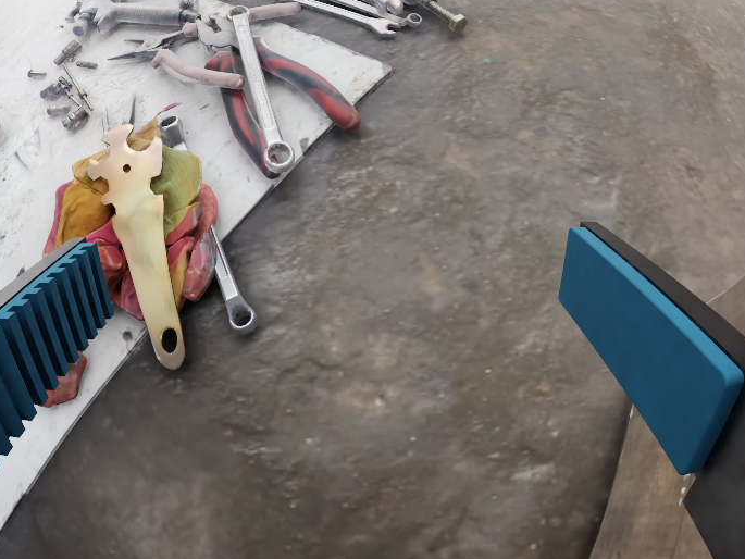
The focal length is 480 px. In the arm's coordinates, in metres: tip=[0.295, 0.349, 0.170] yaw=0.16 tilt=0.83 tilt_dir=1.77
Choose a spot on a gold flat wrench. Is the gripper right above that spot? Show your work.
Gold flat wrench: pixel (133, 219)
Spot straight below the gripper: (365, 402)
Offset right in the picture ≈ -0.138 m
Offset up in the picture ≈ 0.105 m
Picture right, in the arm's axes = (cos(yaw), sin(yaw)) = (cos(0.16), sin(0.16)) = (0.987, 0.159)
Picture up, in the arm's axes = (-sin(yaw), cos(yaw)) = (-0.159, 0.987)
Move = offset right · picture right + offset up · picture up = -0.138 · (0.987, 0.159) + 0.105 · (-0.159, 0.987) = (-0.153, 0.082) m
New position = tip + move = (0.295, 0.349) + (-0.153, 0.082) = (0.142, 0.431) m
Length of the move = √((-0.153)² + 0.082²) = 0.174 m
Lined up (within 0.02 m)? 0.174 ≥ 0.02, so no
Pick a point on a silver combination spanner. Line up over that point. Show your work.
Silver combination spanner: pixel (383, 23)
Spot straight below the gripper: (365, 402)
Offset right in the picture ≈ 0.027 m
Offset up in the picture ≈ 0.309 m
Picture right, in the arm's axes = (cos(yaw), sin(yaw)) = (cos(0.16), sin(0.16)) = (0.987, 0.159)
Picture up, in the arm's axes = (-sin(yaw), cos(yaw)) = (-0.159, 0.987)
Move = offset right · picture right + offset up · picture up = 0.027 · (0.987, 0.159) + 0.309 · (-0.159, 0.987) = (-0.022, 0.309) m
New position = tip + move = (0.295, 0.349) + (-0.022, 0.309) = (0.273, 0.658) m
Length of the move = √((-0.022)² + 0.309²) = 0.310 m
Already lined up (within 0.02 m)? 0.310 ≥ 0.02, so no
